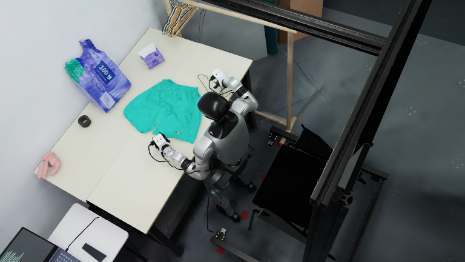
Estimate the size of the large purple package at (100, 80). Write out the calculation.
True size ≈ 32.6 cm
Opposite edges: (79, 58), (119, 100)
Size in pixels = √((119 − 79)² + (100 − 58)²) = 58 px
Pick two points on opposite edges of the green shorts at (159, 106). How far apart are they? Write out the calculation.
True size ≈ 44.5 cm
Opposite edges: (131, 101), (201, 115)
Size in pixels = √((201 − 131)² + (115 − 101)²) = 71 px
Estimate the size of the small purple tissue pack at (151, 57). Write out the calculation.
True size ≈ 13.2 cm
Opposite edges: (144, 47), (157, 64)
Size in pixels = √((157 − 144)² + (64 − 47)²) = 21 px
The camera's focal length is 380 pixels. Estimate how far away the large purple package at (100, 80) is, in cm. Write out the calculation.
Depth = focal length × true size / size in pixels = 380 × 32.6 / 58 = 213.6 cm
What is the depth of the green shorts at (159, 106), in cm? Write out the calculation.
Depth = focal length × true size / size in pixels = 380 × 44.5 / 71 = 238.2 cm
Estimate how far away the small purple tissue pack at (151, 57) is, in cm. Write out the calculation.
Depth = focal length × true size / size in pixels = 380 × 13.2 / 21 = 238.9 cm
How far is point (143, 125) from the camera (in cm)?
223.6
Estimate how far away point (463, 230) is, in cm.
248.5
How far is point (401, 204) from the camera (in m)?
2.62
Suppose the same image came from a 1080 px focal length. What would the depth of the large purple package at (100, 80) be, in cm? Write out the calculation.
Depth = focal length × true size / size in pixels = 1080 × 32.6 / 58 = 607.0 cm
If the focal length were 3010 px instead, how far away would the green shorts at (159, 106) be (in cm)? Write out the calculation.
Depth = focal length × true size / size in pixels = 3010 × 44.5 / 71 = 1886.5 cm
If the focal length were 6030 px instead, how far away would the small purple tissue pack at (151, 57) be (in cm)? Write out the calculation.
Depth = focal length × true size / size in pixels = 6030 × 13.2 / 21 = 3790.3 cm
